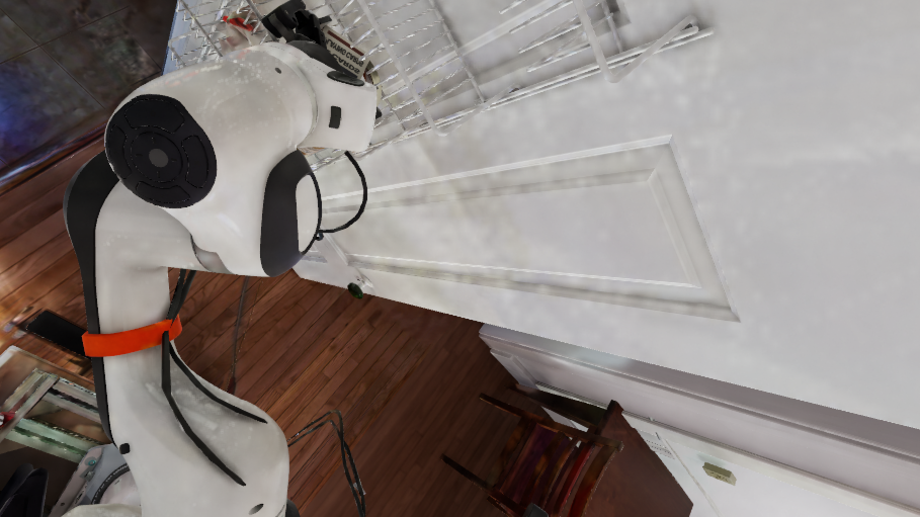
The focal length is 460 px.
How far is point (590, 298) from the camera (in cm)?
64.6
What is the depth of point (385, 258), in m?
1.119
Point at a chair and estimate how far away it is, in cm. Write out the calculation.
Pixel: (534, 471)
Edge pixels: (504, 513), (546, 419)
Apparent span = √((546 - 504)² + (513 - 419)²) = 103 px
True span ≈ 45.3 cm
Distance from the camera = focal length × true span / apparent span = 460 × 45.3 / 103 = 202.3 cm
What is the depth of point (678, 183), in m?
0.444
